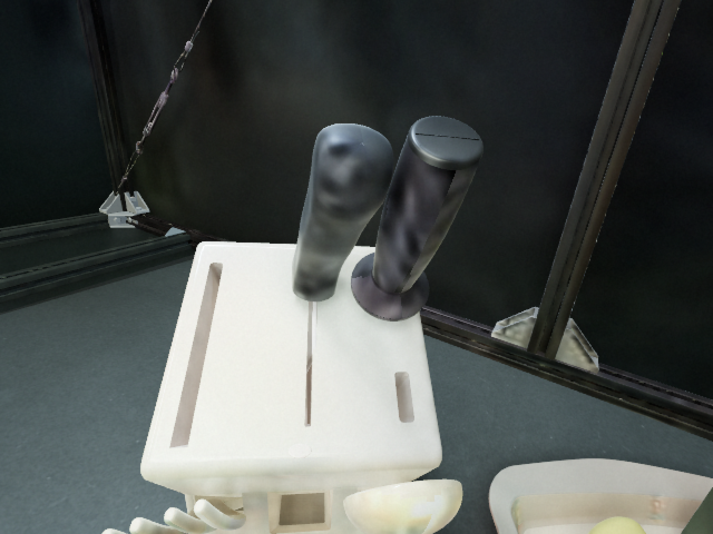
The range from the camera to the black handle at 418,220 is 0.07 m.
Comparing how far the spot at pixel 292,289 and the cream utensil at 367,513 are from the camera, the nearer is the cream utensil at 367,513.
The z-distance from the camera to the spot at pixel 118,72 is 0.48 m.
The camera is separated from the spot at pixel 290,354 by 0.09 m.
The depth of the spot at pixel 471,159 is 0.06 m.
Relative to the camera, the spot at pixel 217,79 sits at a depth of 0.39 m.
